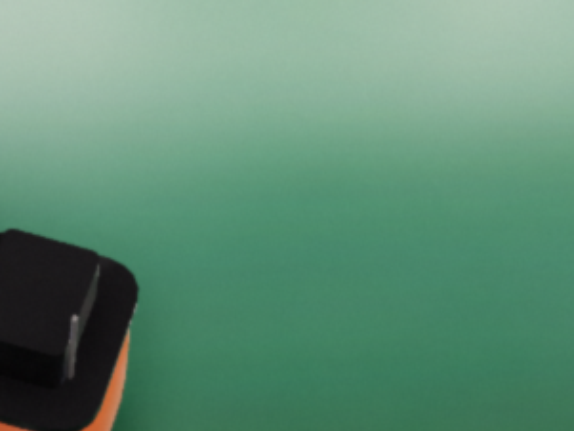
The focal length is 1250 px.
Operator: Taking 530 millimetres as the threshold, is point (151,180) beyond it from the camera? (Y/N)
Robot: N.
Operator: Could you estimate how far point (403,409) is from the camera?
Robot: 212 millimetres.
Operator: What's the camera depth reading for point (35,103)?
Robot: 240 millimetres.
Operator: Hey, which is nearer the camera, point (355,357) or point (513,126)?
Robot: Point (355,357).
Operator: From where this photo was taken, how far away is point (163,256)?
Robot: 222 millimetres.
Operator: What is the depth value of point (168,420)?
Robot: 202 millimetres.
